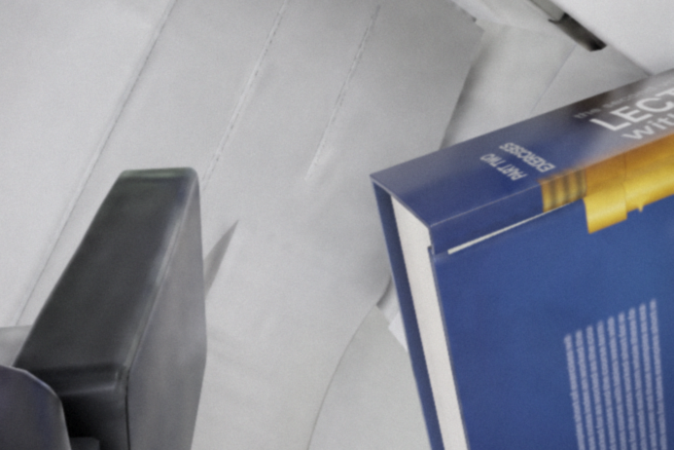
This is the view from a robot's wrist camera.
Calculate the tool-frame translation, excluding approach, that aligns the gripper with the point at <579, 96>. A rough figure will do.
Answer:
right 9cm, down 5cm
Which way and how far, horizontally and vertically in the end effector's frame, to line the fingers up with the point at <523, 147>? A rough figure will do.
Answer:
right 5cm, down 4cm
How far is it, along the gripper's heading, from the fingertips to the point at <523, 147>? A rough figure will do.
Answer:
roughly 16cm
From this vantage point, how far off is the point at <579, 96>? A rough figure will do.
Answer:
roughly 32cm
